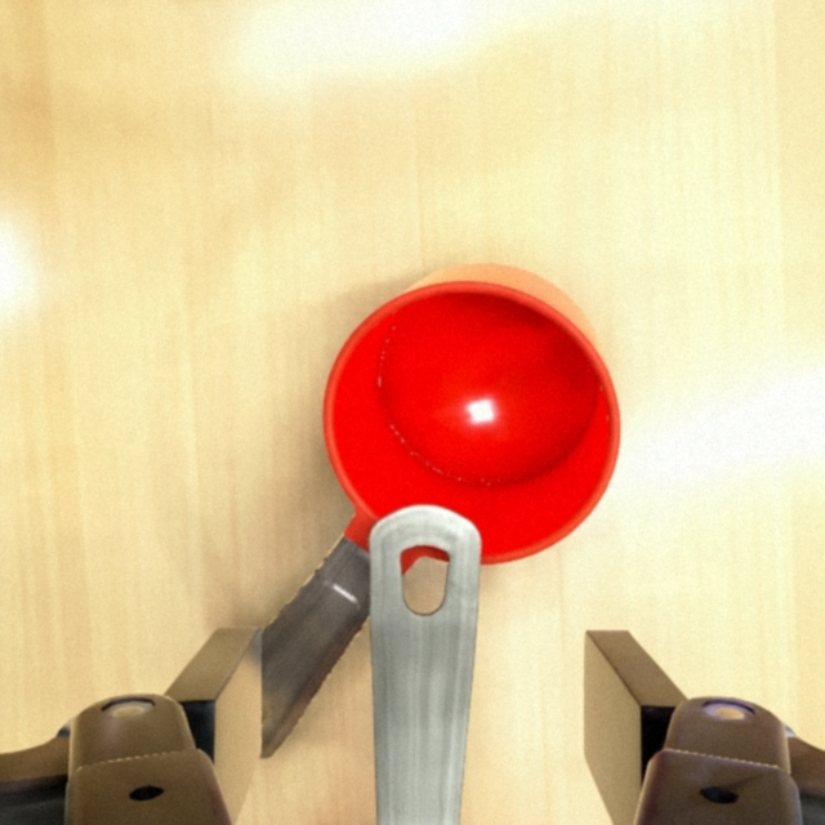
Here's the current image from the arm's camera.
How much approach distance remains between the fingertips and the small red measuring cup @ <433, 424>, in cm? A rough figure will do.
4 centimeters
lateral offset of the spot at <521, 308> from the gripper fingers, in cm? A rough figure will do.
2 centimeters right
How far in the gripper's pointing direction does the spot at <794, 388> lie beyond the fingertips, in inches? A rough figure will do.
2 inches
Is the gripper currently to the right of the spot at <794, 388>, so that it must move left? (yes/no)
No
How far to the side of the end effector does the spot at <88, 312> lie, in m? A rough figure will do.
0.07 meters left
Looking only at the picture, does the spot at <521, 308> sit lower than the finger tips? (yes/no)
No
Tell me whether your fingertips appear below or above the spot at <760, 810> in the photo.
Above
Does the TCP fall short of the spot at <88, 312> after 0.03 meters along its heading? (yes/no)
Yes
